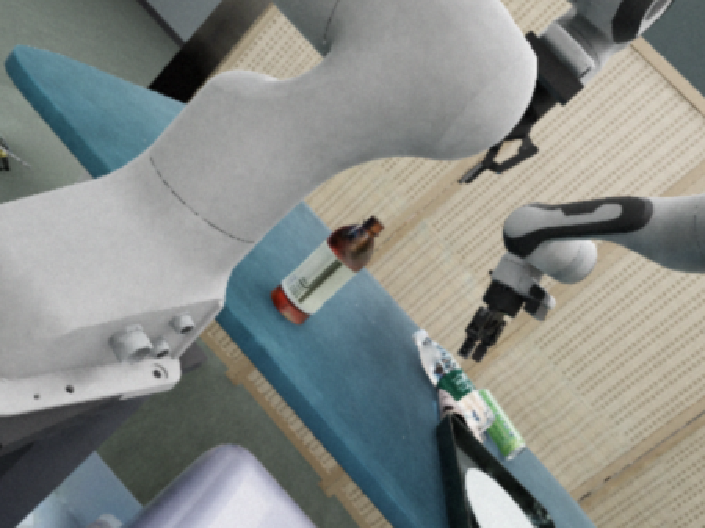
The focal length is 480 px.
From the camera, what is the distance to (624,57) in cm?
137.3

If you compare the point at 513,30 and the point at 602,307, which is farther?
the point at 602,307

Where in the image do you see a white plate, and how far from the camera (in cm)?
[491, 514], 73.8 cm

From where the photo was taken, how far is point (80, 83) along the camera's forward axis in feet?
2.386

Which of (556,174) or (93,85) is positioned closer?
(93,85)

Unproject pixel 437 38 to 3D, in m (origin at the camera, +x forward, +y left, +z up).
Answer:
(0.282, -0.051, 0.135)

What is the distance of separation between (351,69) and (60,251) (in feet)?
0.706

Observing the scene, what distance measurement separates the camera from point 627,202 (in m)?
0.679

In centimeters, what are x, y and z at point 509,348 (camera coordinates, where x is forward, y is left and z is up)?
(152.3, -50.3, -27.0)

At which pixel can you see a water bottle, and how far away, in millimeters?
(441, 368), 958 millimeters

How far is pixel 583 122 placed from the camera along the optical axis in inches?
55.69

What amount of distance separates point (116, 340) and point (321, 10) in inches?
10.28

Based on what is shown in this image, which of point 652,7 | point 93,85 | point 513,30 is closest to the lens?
point 513,30

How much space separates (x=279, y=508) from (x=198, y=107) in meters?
0.304

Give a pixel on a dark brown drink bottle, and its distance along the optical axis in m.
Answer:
[348,248], 0.654 m

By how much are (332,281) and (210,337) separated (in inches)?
47.43

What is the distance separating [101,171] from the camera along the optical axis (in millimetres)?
615

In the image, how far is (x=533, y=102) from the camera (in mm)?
587

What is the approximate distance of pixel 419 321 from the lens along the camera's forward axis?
158.6 centimetres

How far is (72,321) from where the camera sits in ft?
0.982
